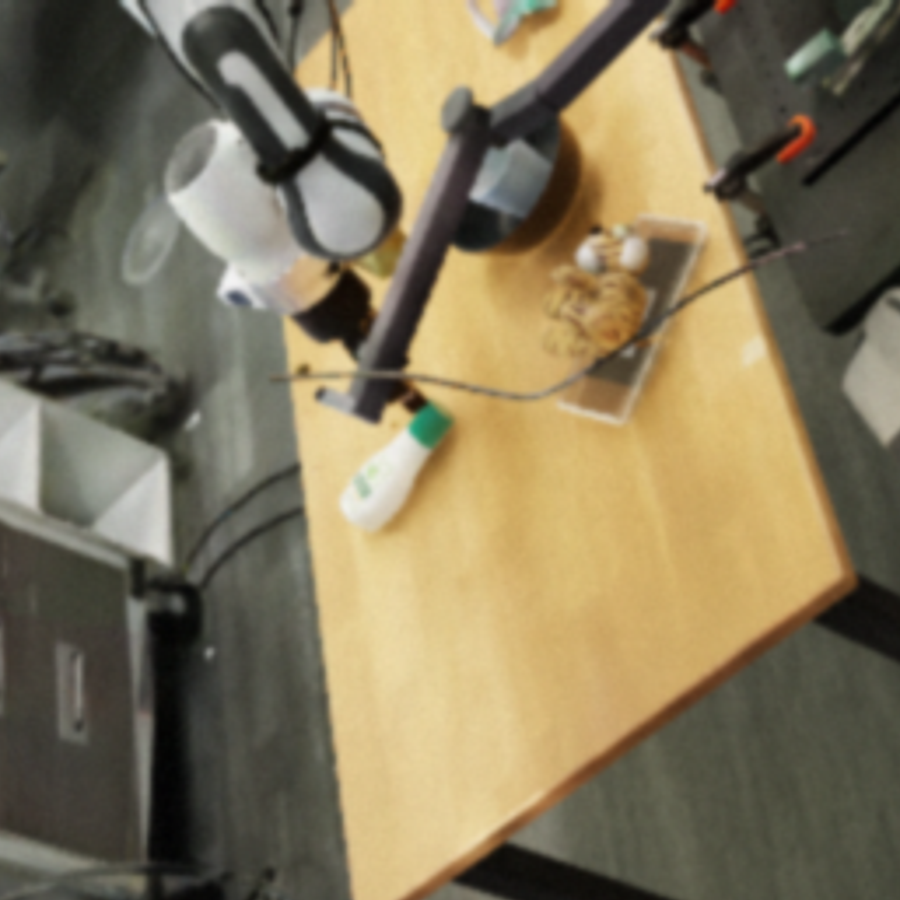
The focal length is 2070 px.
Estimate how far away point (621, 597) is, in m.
1.774
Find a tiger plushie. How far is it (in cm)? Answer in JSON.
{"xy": [611, 253], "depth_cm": 184.1}
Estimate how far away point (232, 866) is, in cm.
347.8
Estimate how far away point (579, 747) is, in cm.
174.8
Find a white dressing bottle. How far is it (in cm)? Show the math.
Location: (372, 513)
Edge pixels: (354, 525), (437, 401)
Apparent size = √((437 − 354)² + (525 − 401)²) = 149 px
True size ≈ 15.1 cm
Depth = focal length × true size / apparent size = 2070 × 15.1 / 149 = 209.8 cm
